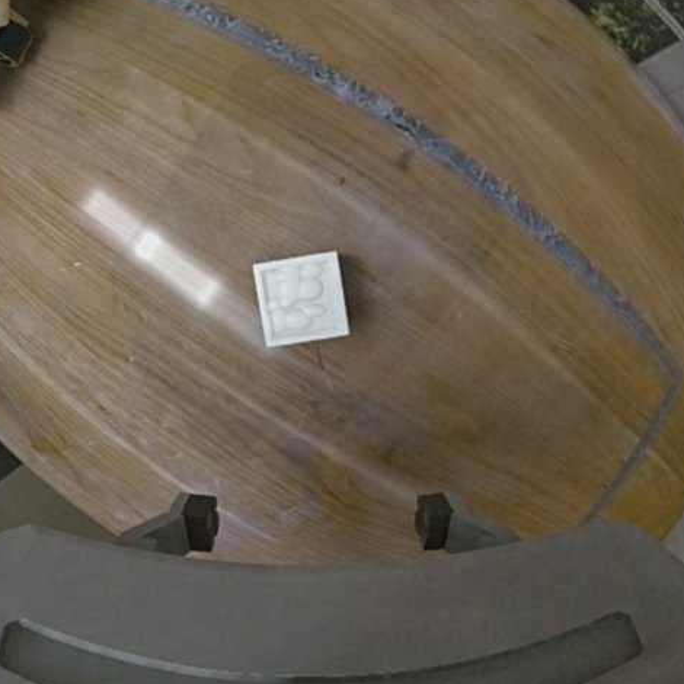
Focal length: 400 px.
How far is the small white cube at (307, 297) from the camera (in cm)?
24.9
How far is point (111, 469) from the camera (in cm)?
31.5
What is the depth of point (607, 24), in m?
0.275
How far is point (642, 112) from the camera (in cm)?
29.3
